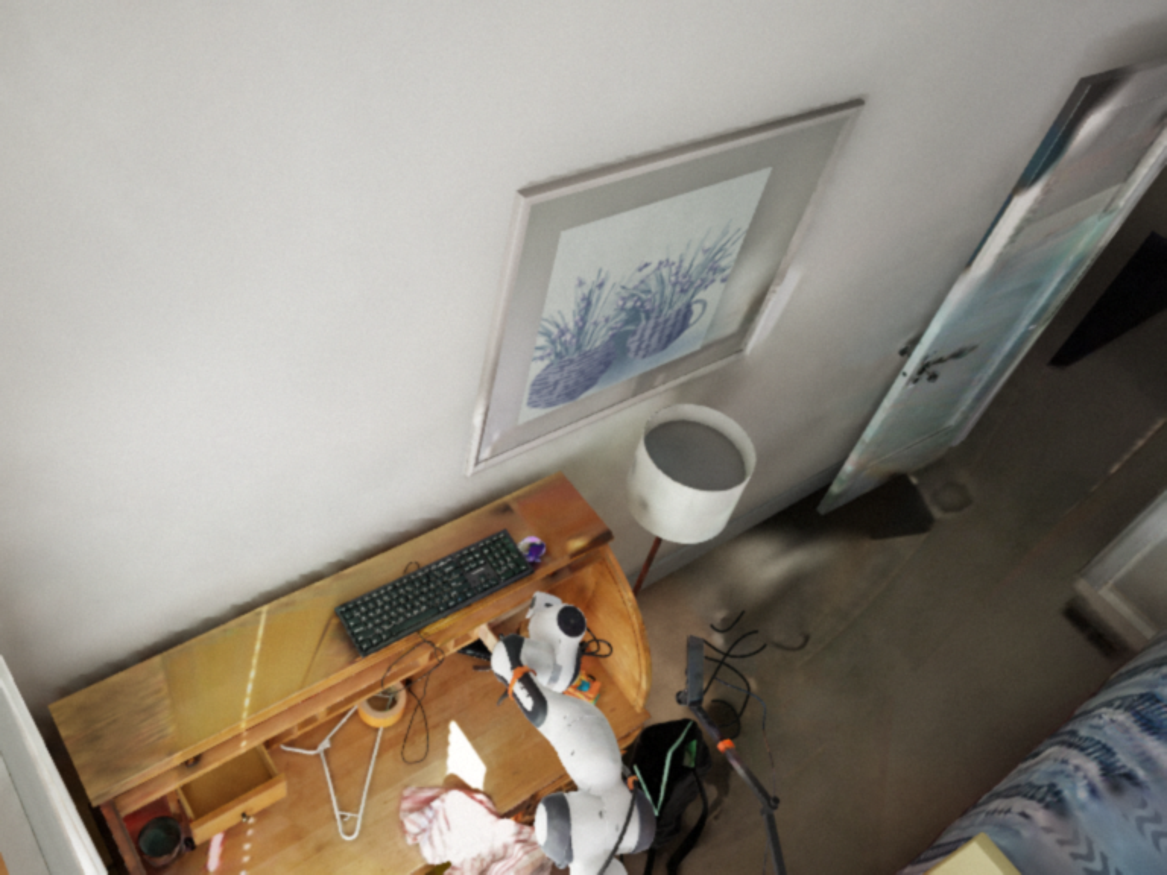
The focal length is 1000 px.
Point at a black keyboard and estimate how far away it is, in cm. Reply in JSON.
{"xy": [383, 603], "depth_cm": 221.3}
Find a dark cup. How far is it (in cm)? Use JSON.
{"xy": [155, 837], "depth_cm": 219.9}
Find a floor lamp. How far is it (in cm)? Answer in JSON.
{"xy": [713, 451], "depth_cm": 266.3}
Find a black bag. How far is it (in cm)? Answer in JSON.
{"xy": [683, 772], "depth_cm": 289.6}
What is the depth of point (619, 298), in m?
2.23
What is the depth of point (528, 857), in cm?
232.1
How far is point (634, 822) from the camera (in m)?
1.76
